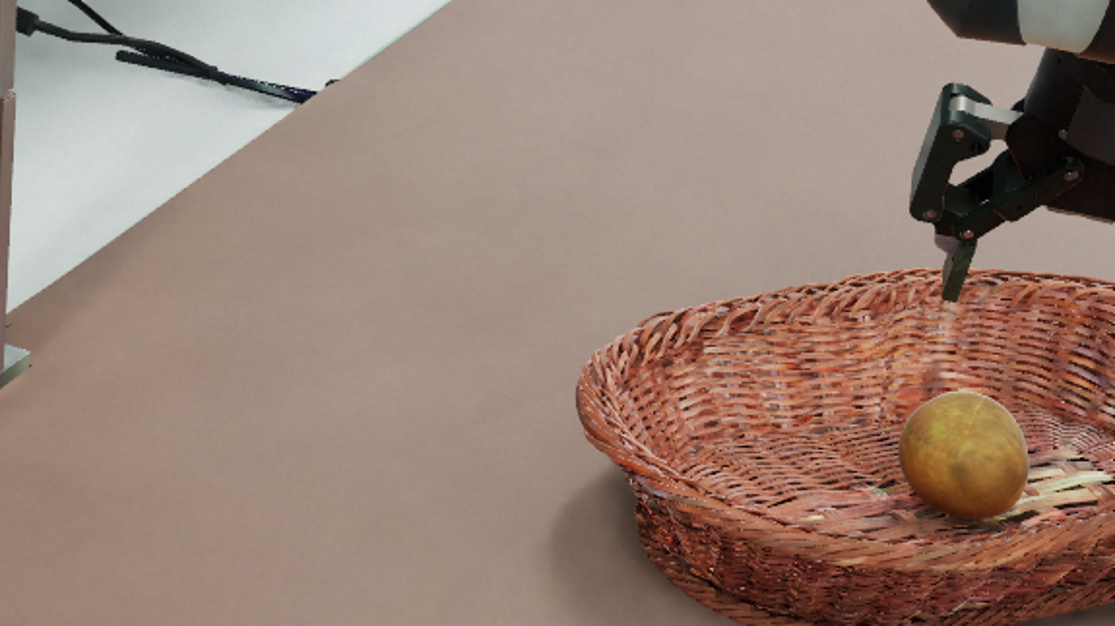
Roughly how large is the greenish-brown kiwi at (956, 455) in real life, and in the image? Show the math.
Physical size ≈ 5.8 cm
Edge pixels: (897, 455), (1027, 455)
Size in pixels = 1027 - 897 = 130 px
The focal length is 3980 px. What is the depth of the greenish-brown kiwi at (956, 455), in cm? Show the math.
Distance from the camera = focal length · physical size / size in pixels = 3980 · 5.8 / 130 = 177.6 cm
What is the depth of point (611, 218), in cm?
211.3
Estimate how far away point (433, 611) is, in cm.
172.5
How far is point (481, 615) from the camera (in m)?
1.726
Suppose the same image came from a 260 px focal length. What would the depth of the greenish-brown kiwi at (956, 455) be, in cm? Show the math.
Distance from the camera = focal length · physical size / size in pixels = 260 · 5.8 / 130 = 11.6 cm
